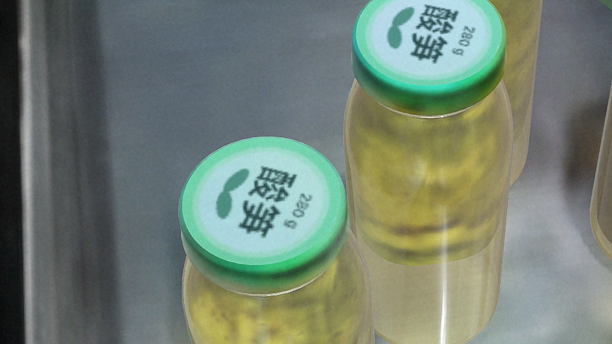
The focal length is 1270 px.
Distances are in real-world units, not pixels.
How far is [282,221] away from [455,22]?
0.099 meters

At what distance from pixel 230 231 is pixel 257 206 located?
0.012m

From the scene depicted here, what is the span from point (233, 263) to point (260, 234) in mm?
13

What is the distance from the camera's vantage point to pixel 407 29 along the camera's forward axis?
0.423 meters

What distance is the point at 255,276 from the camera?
0.367 meters

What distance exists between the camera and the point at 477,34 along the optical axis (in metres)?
0.419

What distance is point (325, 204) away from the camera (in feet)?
1.238

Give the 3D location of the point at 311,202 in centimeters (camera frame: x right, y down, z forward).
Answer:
(0.2, 0.9, 37.8)

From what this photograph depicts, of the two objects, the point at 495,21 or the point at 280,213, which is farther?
the point at 495,21

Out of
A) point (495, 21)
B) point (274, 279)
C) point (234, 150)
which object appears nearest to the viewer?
point (274, 279)

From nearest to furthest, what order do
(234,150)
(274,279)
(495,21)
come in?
(274,279)
(234,150)
(495,21)

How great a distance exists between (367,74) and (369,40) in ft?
0.043

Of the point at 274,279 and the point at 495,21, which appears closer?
the point at 274,279

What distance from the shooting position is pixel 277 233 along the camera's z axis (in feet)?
1.221

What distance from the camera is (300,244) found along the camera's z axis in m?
0.369

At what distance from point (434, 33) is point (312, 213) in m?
0.084

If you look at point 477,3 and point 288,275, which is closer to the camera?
point 288,275

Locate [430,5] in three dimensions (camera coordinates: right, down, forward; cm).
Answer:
(4.2, -5.7, 42.9)

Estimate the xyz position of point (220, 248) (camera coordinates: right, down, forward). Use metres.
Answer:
(-0.025, 0.022, 0.370)

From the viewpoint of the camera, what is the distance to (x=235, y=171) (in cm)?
38.8

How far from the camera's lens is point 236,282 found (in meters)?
0.371

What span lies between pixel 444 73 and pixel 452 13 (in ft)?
0.089

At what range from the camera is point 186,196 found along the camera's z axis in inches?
15.06
